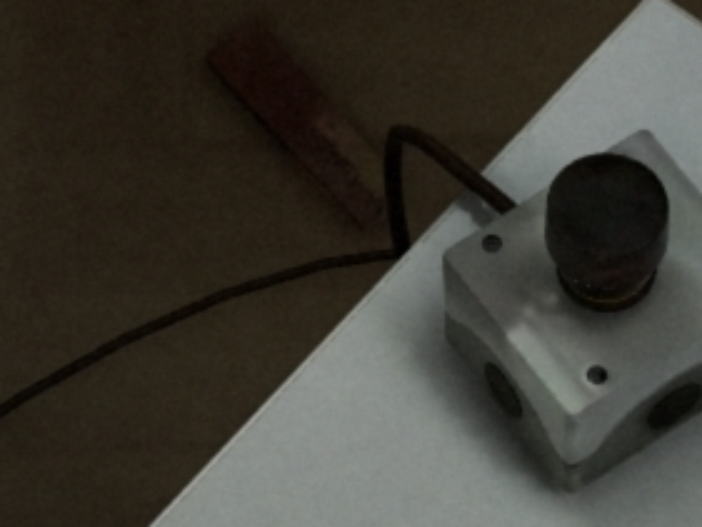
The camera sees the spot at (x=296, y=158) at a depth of 212 centimeters.
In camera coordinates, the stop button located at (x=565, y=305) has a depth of 120 centimeters.
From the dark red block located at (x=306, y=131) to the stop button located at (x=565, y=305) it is 93 centimeters.
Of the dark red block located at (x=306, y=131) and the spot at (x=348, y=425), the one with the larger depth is the dark red block located at (x=306, y=131).
